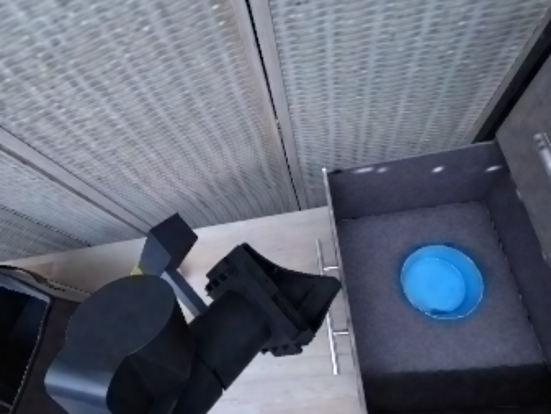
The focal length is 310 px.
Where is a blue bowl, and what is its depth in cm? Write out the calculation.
Position in the image: (442, 287)
Edge pixels: (441, 245), (441, 318)
Span in pixels = 318 - 245 = 73 px
True span ~ 11.8 cm
Distance from the camera = focal length * true span / span in pixels = 310 * 11.8 / 73 = 50.1 cm
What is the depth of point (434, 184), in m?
0.496
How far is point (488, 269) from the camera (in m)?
0.523
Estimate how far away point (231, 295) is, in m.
0.255
